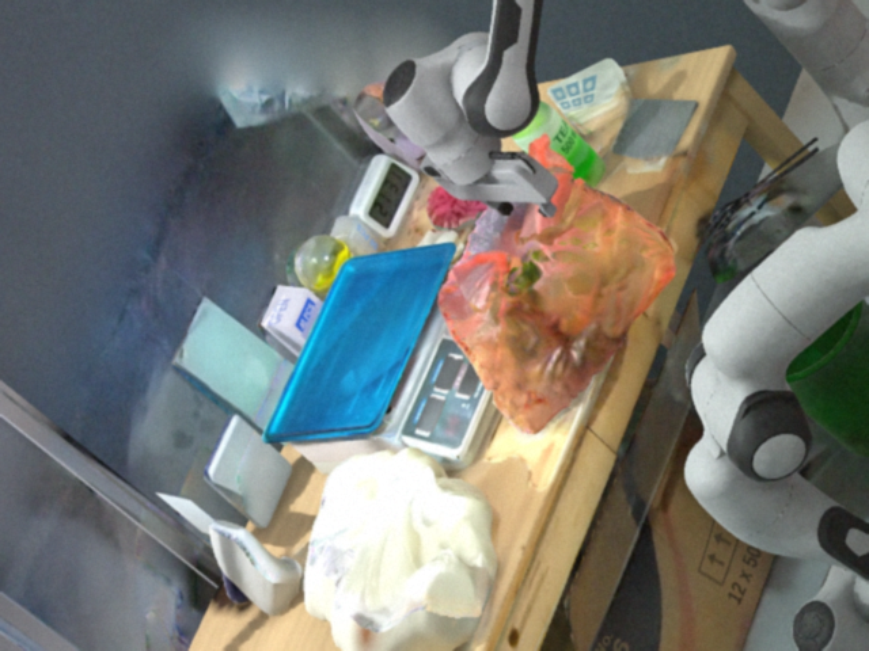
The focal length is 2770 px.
Query: Give the depth of the white code scanner near (266,575) relative to the camera.
[a] 2.6 m [b] 4.0 m
Result: b
Query: I want to know how far the white rectangular panel near (254,487) is from the pale green rectangular slab near (242,373).
[a] 0.2 m [b] 0.1 m
Result: a
